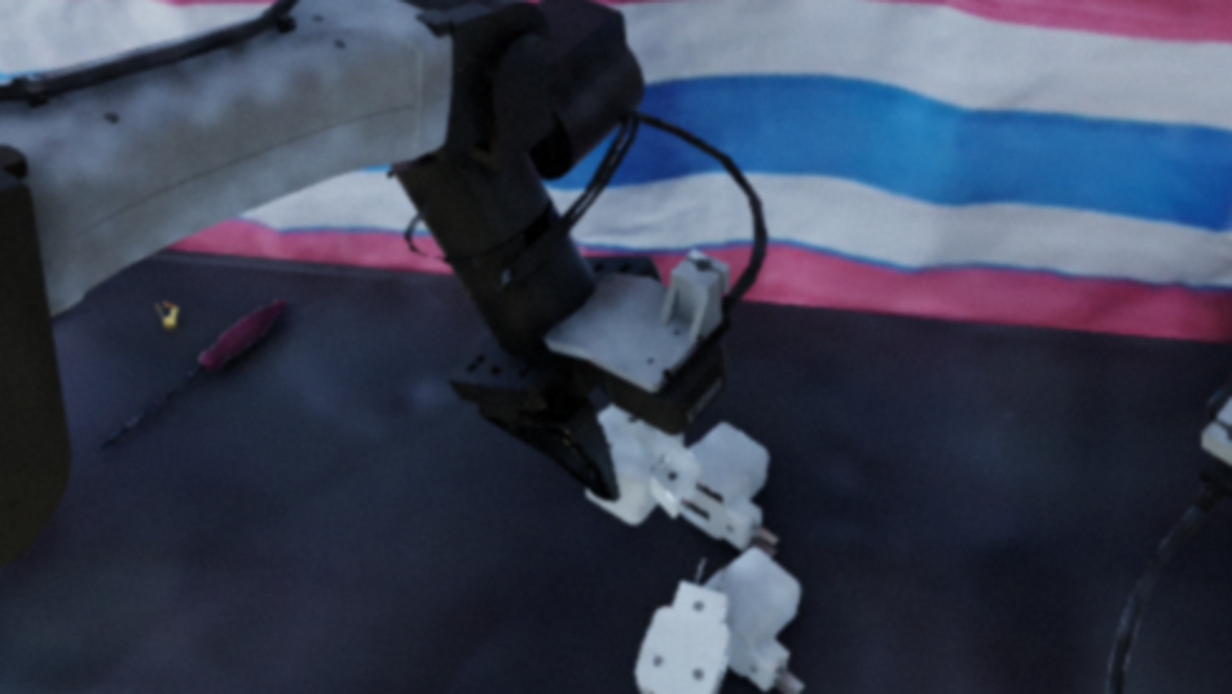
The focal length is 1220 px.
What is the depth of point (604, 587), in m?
0.706
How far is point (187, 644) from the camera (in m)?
0.688
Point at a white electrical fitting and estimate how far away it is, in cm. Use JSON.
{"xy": [768, 599], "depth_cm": 65.3}
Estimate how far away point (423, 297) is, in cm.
85.5
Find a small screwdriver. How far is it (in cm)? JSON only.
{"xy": [232, 343], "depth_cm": 81.2}
